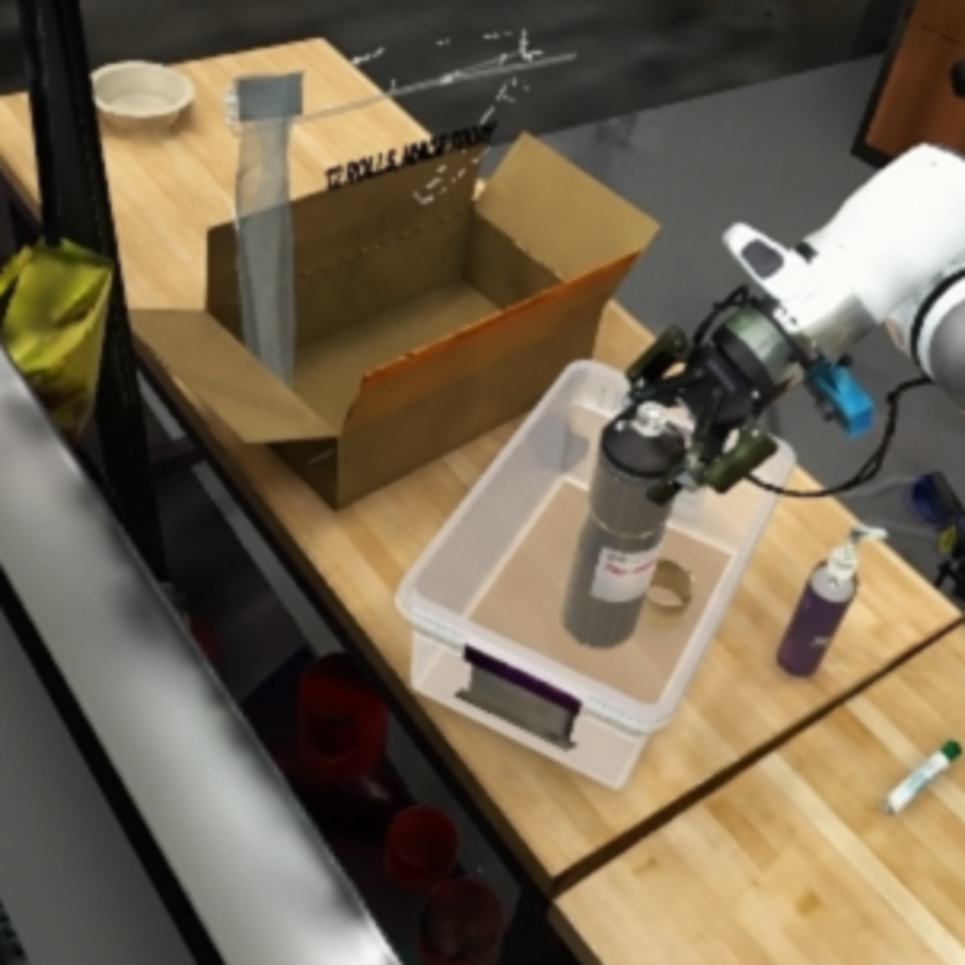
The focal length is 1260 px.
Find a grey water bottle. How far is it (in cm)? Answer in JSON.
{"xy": [587, 619], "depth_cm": 110.8}
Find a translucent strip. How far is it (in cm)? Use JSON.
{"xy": [269, 170], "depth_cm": 120.9}
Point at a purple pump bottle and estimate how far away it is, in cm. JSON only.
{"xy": [807, 651], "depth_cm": 129.1}
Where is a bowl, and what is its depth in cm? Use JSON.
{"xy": [119, 97], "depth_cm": 190.5}
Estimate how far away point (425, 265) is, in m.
1.649
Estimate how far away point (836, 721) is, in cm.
129.7
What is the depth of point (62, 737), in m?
0.373
